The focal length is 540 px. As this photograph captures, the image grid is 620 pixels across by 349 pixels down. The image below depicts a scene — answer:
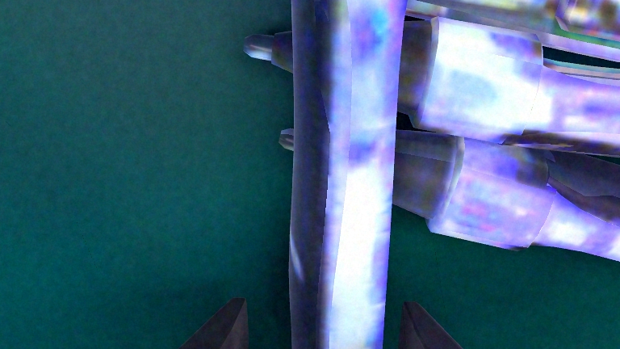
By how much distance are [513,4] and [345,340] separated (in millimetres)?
68

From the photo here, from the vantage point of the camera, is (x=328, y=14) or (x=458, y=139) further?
(x=458, y=139)

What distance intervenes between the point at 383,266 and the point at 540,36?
0.048m

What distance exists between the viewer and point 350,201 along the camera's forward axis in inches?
3.33

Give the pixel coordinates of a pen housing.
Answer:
(325,52)

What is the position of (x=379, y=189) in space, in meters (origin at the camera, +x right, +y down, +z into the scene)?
(0.011, 0.002, 0.085)

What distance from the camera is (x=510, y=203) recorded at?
0.323ft

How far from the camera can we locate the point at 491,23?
0.308 feet

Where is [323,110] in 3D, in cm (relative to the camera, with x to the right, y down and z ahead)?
(0.2, -0.9, 7.9)

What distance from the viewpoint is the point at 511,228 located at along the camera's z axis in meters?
0.101

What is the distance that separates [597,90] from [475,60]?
0.069ft

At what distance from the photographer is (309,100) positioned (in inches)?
3.17

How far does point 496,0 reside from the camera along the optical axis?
0.326ft

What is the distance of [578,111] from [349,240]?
0.044m

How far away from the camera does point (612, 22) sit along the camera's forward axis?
0.094 metres

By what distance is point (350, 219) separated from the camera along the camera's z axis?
0.086 metres
